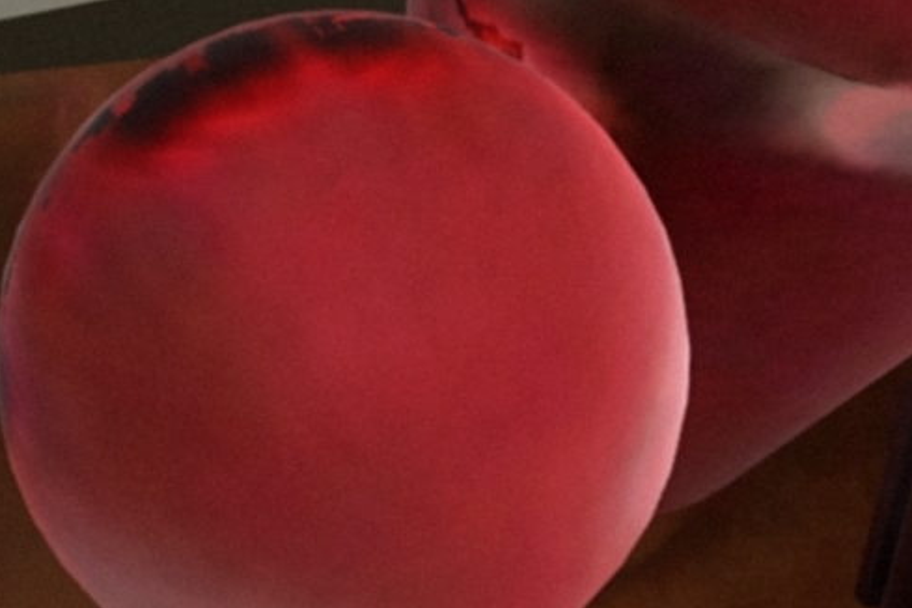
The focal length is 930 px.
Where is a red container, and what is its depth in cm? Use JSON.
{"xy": [431, 360], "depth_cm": 7.0}
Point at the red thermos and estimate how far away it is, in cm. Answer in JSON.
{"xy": [829, 202], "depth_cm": 11.1}
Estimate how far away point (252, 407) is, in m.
0.07
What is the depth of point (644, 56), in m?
0.10
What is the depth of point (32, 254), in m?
0.08
